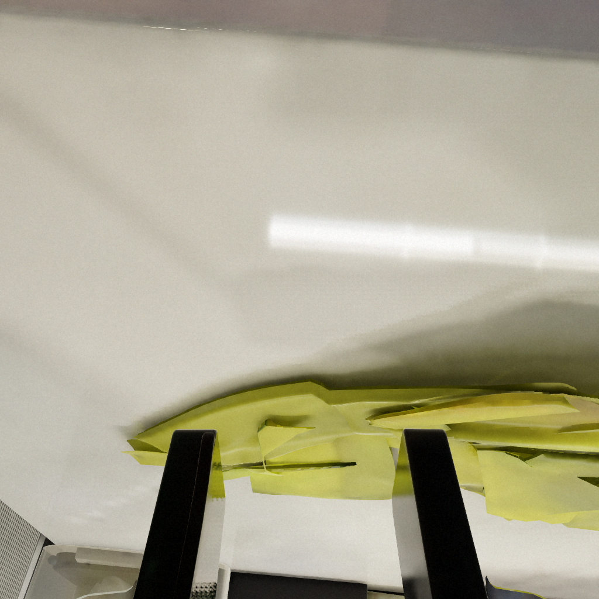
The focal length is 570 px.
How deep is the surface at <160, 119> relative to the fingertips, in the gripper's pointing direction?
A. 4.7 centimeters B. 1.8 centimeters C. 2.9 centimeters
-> A
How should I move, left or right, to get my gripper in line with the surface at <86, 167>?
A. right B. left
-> B
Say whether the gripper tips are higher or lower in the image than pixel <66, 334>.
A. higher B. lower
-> B
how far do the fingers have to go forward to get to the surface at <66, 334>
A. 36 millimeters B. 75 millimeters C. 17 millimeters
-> B
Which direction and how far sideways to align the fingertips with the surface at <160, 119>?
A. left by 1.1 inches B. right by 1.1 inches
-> A
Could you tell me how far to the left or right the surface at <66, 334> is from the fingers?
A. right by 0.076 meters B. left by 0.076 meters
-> B
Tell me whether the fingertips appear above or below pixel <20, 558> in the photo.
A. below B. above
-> B
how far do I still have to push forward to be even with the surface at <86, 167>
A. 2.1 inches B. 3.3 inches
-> A
